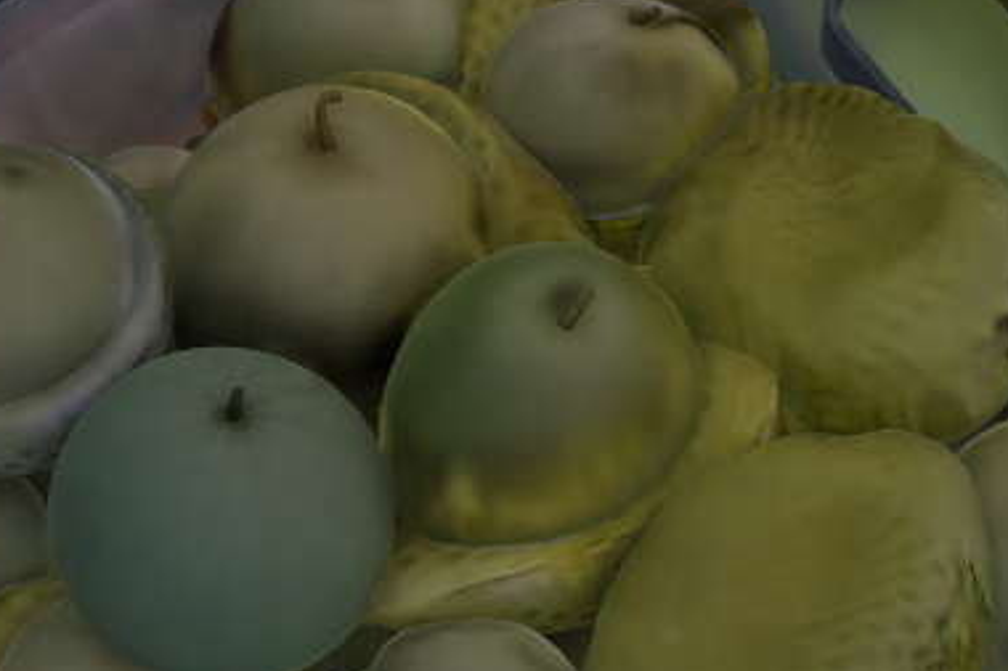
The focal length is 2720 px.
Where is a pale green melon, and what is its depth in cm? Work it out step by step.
Position in the image: (179, 470)
Edges: (47, 517), (395, 517)
Apparent size = 395 − 47 = 348 px
Actual size ≈ 10.1 cm
Depth = focal length × actual size / apparent size = 2720 × 10.1 / 348 = 78.9 cm
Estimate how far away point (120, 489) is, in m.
0.77
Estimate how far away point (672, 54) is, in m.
0.86
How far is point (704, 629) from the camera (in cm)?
75.3
